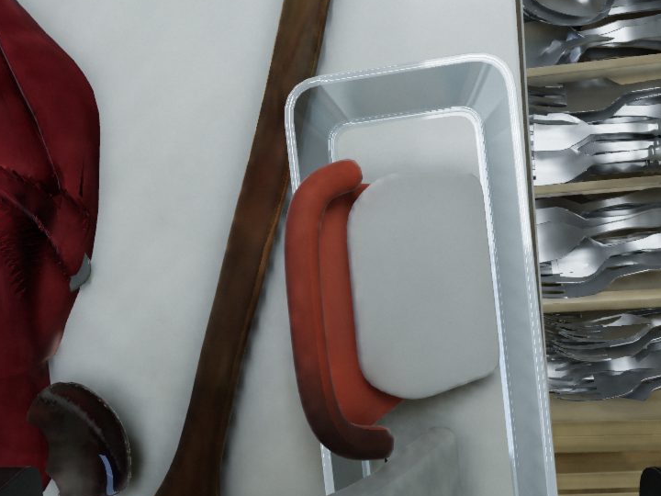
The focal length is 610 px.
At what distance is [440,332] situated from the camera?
187 mm

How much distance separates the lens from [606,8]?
35.1cm

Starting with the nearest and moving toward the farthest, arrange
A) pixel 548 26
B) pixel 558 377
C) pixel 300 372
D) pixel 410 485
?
1. pixel 300 372
2. pixel 410 485
3. pixel 548 26
4. pixel 558 377

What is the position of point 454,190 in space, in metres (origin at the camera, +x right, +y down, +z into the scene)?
(0.040, -0.018, 0.192)

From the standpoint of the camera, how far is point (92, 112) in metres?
0.223

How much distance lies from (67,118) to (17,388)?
0.098m

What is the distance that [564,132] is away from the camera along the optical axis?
357 mm

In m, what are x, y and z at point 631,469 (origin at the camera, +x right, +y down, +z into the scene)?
(0.167, 0.123, 0.335)

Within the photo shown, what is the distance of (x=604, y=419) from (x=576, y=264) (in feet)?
0.308

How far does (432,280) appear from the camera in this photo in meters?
0.186

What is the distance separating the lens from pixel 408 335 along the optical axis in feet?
0.593

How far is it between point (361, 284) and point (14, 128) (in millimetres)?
133

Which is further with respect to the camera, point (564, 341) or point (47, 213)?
point (564, 341)

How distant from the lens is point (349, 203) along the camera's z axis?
0.585 feet

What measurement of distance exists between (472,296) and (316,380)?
0.219ft

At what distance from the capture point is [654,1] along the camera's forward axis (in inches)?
14.01

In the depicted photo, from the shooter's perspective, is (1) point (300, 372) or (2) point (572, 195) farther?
(2) point (572, 195)

